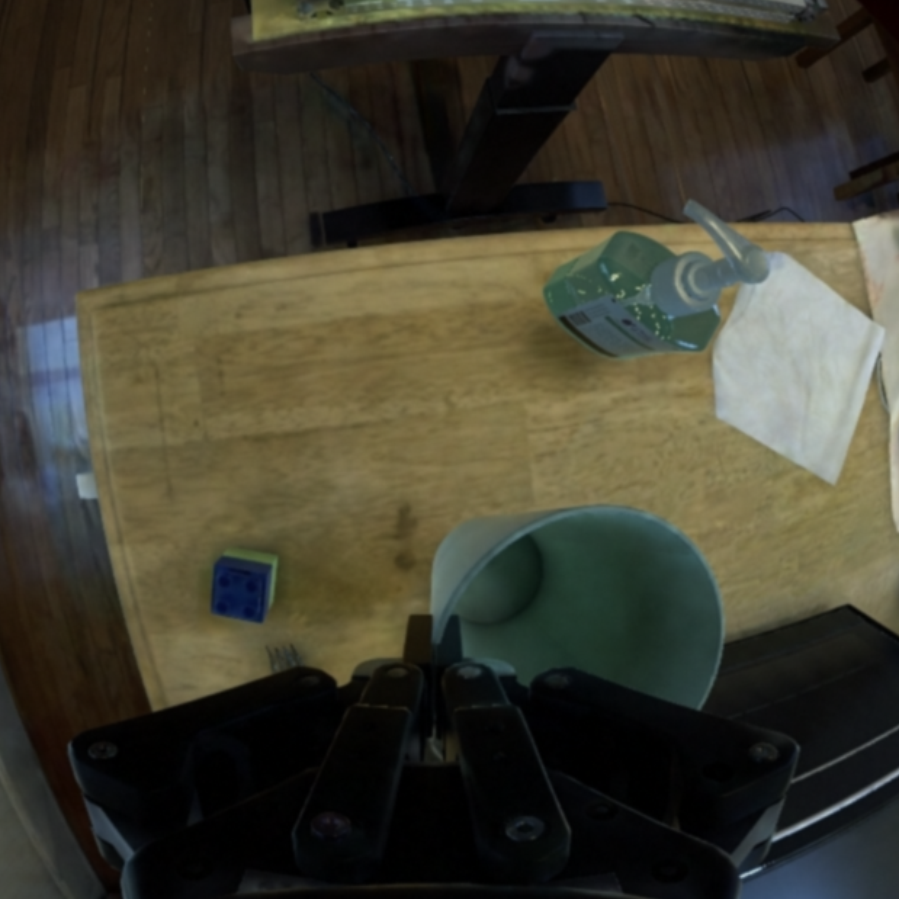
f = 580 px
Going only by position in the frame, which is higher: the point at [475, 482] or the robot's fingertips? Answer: the point at [475, 482]
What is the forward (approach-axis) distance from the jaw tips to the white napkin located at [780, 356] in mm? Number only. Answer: 220
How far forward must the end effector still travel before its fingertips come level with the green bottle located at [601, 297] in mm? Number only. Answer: 119
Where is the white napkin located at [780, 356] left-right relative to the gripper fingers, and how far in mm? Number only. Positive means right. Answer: +258
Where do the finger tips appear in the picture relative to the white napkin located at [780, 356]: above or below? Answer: below
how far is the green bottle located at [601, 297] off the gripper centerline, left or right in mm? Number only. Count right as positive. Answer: +83
